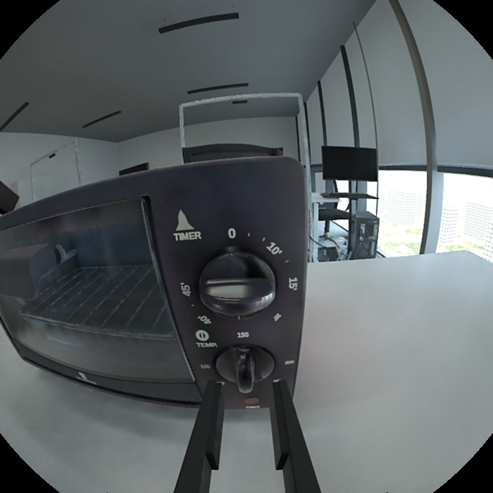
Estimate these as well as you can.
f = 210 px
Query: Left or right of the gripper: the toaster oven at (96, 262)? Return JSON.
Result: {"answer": "left"}
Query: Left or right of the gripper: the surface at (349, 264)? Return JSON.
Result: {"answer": "right"}
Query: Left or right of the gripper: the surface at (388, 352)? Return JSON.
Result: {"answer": "right"}
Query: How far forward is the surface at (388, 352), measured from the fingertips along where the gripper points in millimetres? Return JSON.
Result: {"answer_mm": 89}
